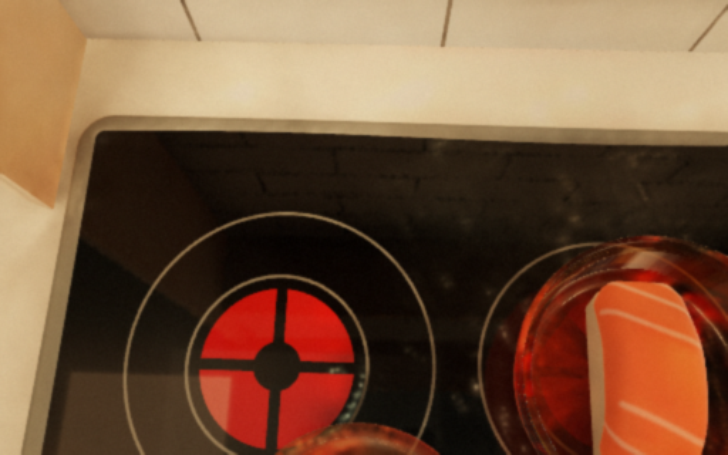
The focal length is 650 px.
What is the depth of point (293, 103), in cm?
25.6
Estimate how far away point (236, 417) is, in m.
0.216
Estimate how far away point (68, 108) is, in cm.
25.3
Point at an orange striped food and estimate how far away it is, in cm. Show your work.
Position in the image: (634, 376)
Opposite edges: (588, 371), (705, 365)
Apparent span = sqrt((705 - 588)**2 + (371 - 365)**2) = 117 px
Real span ~ 3.5 cm
Depth = focal length * real span / apparent span = 650 * 3.5 / 117 = 19.4 cm
